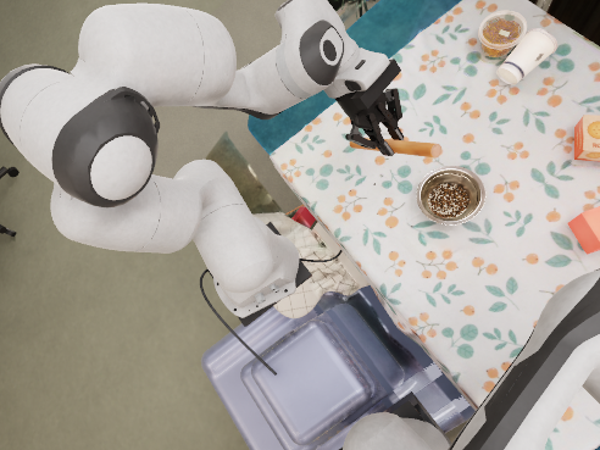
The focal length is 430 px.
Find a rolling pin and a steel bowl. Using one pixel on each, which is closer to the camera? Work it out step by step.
Rolling pin: at (418, 148), depth ≈ 78.2 cm
Steel bowl: at (472, 185), depth ≈ 92.5 cm
Depths: 78.2 < 92.5
Closer to the camera: rolling pin
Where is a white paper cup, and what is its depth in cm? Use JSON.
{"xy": [510, 71], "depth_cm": 94.1}
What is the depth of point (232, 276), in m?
0.67
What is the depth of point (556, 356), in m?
0.32
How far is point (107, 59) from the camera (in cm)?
42.5
